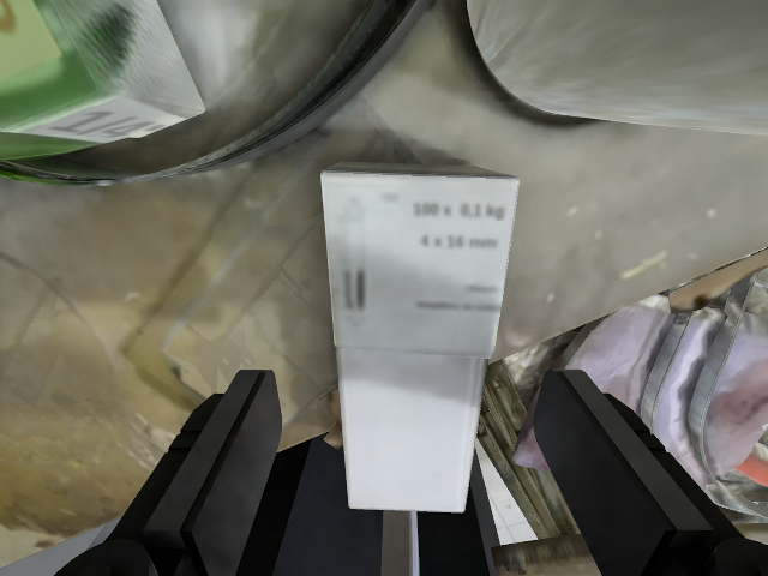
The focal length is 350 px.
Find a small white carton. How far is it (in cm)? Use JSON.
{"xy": [405, 226], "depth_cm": 7.3}
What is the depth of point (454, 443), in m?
0.10
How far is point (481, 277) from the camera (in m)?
0.08
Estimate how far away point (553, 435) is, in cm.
7.9
